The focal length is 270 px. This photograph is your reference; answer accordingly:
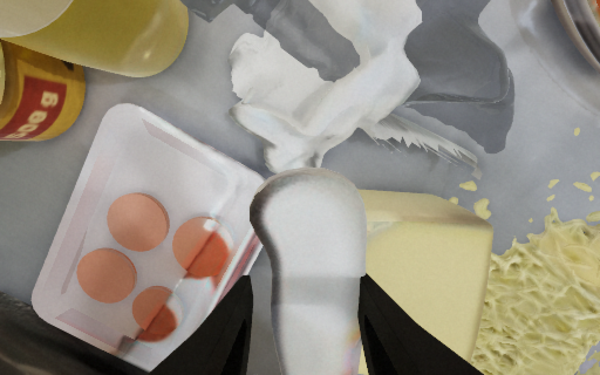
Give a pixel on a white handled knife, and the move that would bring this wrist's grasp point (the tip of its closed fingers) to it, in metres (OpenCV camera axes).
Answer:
(320, 281), offset (0.006, -0.004, -0.007)

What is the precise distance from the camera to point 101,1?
0.115m

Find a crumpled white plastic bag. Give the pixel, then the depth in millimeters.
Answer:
(259, 75), 189 millimeters

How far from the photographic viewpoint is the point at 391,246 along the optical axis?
13.6 cm

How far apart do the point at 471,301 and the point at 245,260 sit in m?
0.150

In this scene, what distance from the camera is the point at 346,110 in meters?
0.154

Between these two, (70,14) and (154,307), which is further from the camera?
(154,307)

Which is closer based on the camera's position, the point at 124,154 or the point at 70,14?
the point at 70,14

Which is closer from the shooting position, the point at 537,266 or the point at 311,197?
the point at 311,197

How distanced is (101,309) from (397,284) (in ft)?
0.785

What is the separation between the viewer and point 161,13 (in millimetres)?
150

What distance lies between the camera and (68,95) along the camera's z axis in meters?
0.186

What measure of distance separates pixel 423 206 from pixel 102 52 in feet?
0.639

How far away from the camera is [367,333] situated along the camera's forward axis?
89 mm

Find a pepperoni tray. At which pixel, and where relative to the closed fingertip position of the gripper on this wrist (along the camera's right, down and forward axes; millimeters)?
(138,182), offset (-123, -42, 97)

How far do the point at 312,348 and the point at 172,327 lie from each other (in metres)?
0.160

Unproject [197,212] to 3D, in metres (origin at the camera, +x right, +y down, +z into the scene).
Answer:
(-0.079, 0.019, 0.203)

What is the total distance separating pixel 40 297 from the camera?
213mm

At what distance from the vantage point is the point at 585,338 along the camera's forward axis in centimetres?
18.6

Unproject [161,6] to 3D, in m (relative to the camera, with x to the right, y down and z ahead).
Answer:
(-0.078, -0.101, 0.148)
